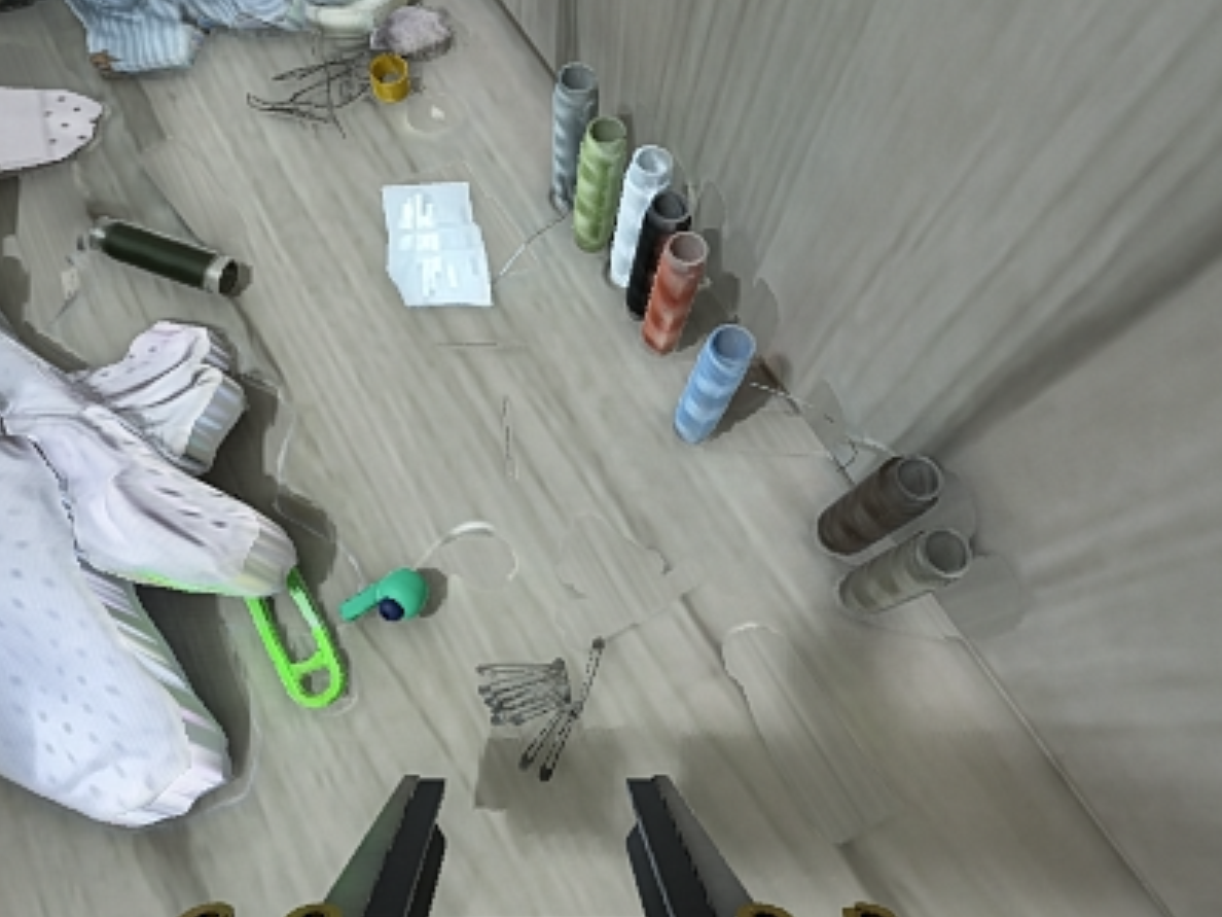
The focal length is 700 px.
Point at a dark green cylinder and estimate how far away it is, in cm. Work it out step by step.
Location: (205, 267)
Edges: (89, 231), (236, 280)
Size in the image = sqrt((236 - 89)^2 + (280 - 231)^2) = 155 px
Actual size: about 6.3 cm
Depth = focal length * actual size / size in the image = 700 * 6.3 / 155 = 28.5 cm
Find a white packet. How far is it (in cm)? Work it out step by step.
Location: (427, 217)
Edges: (388, 249), (484, 241)
Size in the image = sqrt((484 - 388)^2 + (249 - 241)^2) = 96 px
Actual size: about 4.1 cm
Depth = focal length * actual size / size in the image = 700 * 4.1 / 96 = 29.9 cm
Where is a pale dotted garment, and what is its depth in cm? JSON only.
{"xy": [35, 544], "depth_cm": 21.3}
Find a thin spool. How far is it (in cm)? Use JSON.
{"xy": [865, 597], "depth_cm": 23.5}
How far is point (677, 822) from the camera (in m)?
0.17
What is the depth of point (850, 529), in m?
0.23
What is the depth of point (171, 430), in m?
0.24
